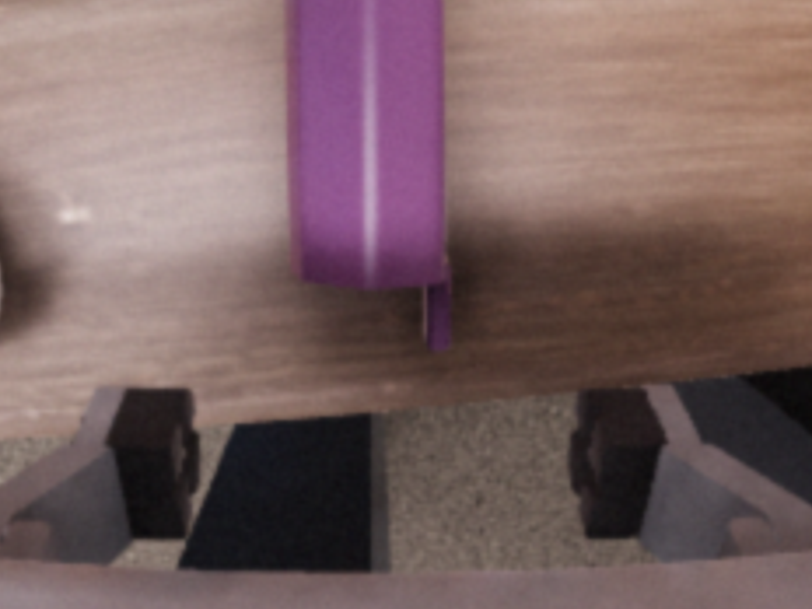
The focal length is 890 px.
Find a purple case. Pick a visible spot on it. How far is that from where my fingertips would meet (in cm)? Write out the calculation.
Where the fingertips would meet: at (385, 419), depth: about 13.8 cm
Purple case: at (393, 26), depth: about 18.7 cm
Forward = object depth - fingertip depth = 18.7 - 13.8 = 4.9 cm
Right of the fingertips: about 0.3 cm
Down from the fingertips: about -8.0 cm
Distance = sqrt(forward^2 + right^2 + down^2) = sqrt(4.9^2 + 0.3^2 + (-8.0)^2) = 9.4 cm
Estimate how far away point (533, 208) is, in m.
0.23
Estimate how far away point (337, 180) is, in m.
0.20
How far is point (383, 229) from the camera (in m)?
0.20
